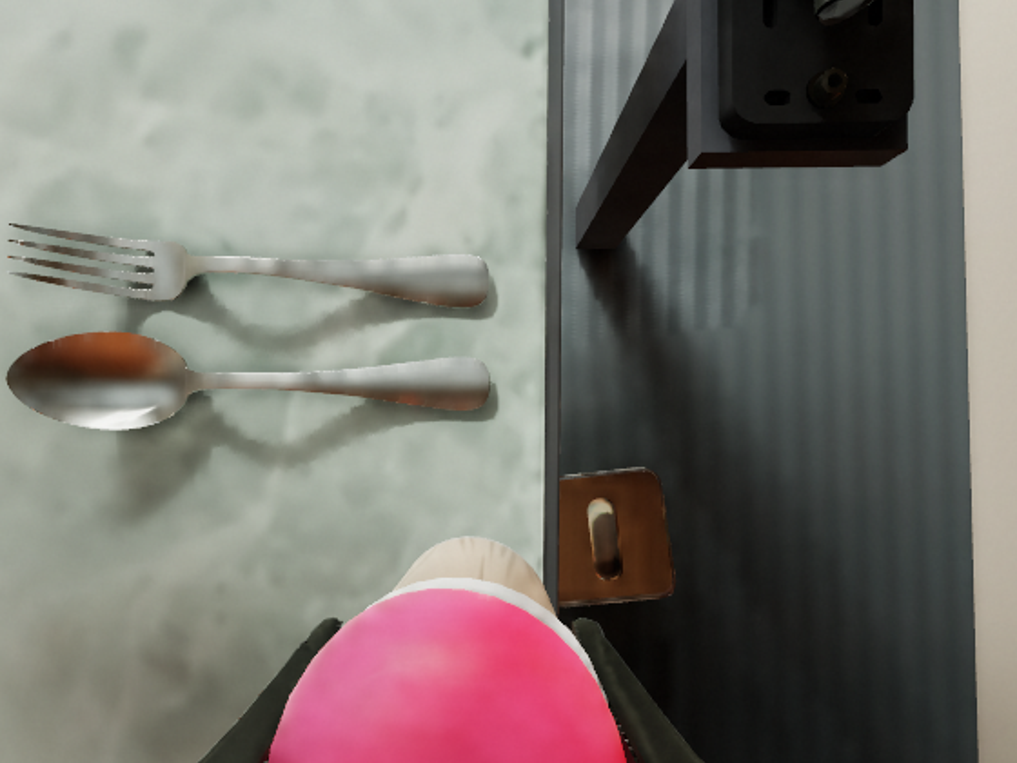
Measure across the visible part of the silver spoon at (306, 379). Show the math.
Real span ≈ 19.0 cm
Opposite edges: (5, 379), (489, 379)
Span in pixels = 489 - 5 = 484 px
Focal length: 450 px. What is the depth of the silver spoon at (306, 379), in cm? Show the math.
Depth = focal length * real span / span in pixels = 450 * 19.0 / 484 = 17.7 cm
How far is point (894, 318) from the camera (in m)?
0.501
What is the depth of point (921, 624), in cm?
50.0
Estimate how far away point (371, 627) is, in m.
0.061
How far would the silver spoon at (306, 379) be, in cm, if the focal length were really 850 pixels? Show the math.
Depth = focal length * real span / span in pixels = 850 * 19.0 / 484 = 33.4 cm
